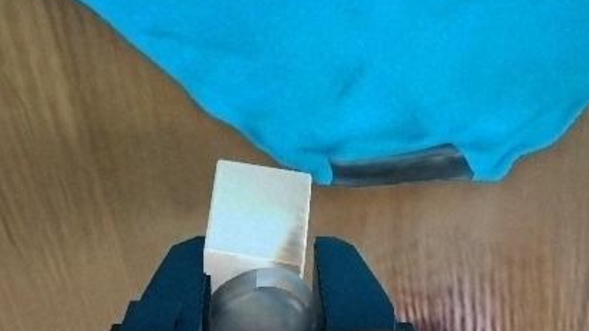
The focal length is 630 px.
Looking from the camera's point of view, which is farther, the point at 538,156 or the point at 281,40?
the point at 538,156

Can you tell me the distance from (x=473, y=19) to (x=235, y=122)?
9.0 centimetres

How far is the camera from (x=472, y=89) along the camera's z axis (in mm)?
228

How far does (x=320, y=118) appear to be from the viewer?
0.228 m

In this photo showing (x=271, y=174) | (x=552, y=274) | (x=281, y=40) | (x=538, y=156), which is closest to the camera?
(x=271, y=174)

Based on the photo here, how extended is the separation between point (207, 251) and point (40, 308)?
141 mm

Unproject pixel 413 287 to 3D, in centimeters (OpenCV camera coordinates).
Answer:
(5.0, 5.1, 26.6)

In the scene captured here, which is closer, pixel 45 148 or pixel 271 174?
pixel 271 174

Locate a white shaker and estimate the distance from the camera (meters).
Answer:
[260,198], 0.184 meters

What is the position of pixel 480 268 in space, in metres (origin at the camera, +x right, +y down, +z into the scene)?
(0.077, 0.043, 0.265)

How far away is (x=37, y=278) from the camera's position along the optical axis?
0.254m

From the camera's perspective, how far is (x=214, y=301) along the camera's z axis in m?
0.155

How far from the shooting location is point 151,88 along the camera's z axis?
22.7 cm

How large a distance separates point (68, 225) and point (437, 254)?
150mm

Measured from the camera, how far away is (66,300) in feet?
0.851

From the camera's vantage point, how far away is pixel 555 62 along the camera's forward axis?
8.93 inches

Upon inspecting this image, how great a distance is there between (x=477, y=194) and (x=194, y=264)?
0.133 m

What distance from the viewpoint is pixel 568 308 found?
27.5 centimetres
